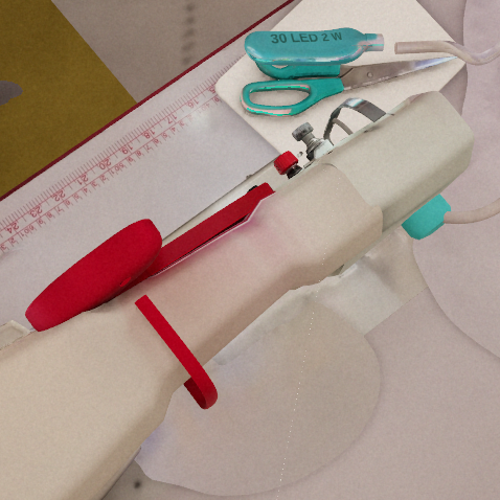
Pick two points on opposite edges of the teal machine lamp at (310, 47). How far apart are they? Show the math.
Physical size ≈ 9.3 cm
Edge pixels: (244, 50), (383, 44)
Apparent size = √((383 − 244)² + (50 − 44)²) = 139 px
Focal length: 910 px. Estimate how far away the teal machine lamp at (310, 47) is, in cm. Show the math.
Depth = focal length × physical size ÷ apparent size = 910 × 9.3 ÷ 139 = 60.9 cm
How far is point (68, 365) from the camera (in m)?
0.548
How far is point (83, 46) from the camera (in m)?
1.356
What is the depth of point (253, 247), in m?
0.569
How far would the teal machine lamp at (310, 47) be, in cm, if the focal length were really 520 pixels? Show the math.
Depth = focal length × physical size ÷ apparent size = 520 × 9.3 ÷ 139 = 34.8 cm
